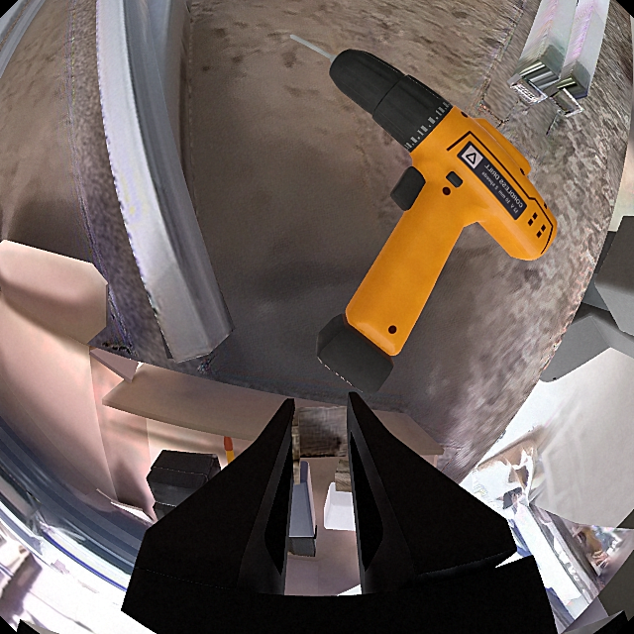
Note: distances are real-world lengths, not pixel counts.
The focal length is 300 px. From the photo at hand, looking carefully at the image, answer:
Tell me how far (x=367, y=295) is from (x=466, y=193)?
0.089 metres

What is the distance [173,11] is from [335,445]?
30.4 centimetres

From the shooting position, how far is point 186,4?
135mm

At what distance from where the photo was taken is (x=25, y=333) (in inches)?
8.97

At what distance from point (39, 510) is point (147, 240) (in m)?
0.487

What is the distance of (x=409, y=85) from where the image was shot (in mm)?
135

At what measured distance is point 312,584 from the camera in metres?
0.259

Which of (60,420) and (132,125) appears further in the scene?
(60,420)

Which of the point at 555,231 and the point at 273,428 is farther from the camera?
the point at 555,231

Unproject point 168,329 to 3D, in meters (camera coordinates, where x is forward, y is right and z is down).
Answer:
(0.136, -0.073, 0.006)

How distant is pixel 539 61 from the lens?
12.0 centimetres

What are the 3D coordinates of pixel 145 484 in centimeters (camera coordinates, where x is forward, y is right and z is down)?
(26.9, -19.8, 19.4)

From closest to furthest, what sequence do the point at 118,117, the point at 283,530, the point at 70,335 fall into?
the point at 283,530, the point at 118,117, the point at 70,335

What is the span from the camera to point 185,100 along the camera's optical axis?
168mm

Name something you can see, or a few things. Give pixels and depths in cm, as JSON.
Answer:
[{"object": "yellow cordless drill", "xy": [446, 187], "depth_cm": 15.6}, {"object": "white profile bar", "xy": [524, 81], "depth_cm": 13.6}, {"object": "long grey aluminium profile", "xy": [138, 180], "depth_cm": 11.7}]

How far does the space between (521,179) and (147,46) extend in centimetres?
26.0

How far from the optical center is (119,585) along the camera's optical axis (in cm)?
25.3

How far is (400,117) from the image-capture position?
0.480 ft
